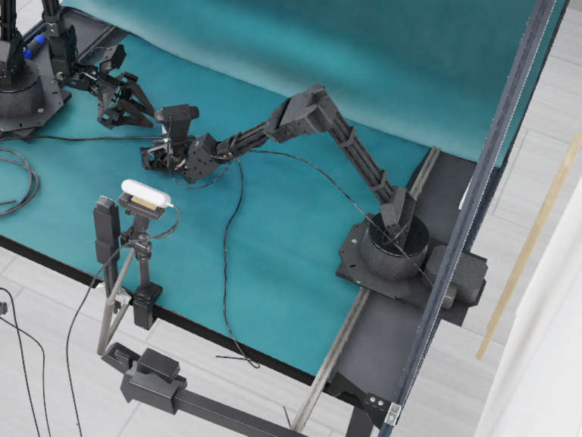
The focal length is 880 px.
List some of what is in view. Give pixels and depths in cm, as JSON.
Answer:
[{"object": "coiled dark grey cable", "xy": [12, 209], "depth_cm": 184.1}]

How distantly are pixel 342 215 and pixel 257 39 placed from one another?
0.51 meters

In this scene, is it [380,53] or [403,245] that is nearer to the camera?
[403,245]

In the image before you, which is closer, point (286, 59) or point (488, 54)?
point (488, 54)

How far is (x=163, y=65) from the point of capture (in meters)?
2.21

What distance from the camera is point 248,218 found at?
189.7 centimetres

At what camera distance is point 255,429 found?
1.25m

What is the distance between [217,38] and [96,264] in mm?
710

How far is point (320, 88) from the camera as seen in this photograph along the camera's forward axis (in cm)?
159.5

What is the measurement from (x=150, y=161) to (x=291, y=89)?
45.1cm

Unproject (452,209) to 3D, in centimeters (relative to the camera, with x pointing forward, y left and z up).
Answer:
(197.7, -36.0, 2.0)

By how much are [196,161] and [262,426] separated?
663 mm

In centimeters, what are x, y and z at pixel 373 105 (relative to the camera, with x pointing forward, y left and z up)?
(211.1, -19.8, 27.1)

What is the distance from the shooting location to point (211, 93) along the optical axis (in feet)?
7.08

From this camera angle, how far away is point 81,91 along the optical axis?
211.7 centimetres

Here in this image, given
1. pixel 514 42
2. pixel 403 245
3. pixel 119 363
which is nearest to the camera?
pixel 119 363

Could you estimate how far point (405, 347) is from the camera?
1.72 m

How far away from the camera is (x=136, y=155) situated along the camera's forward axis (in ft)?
6.54
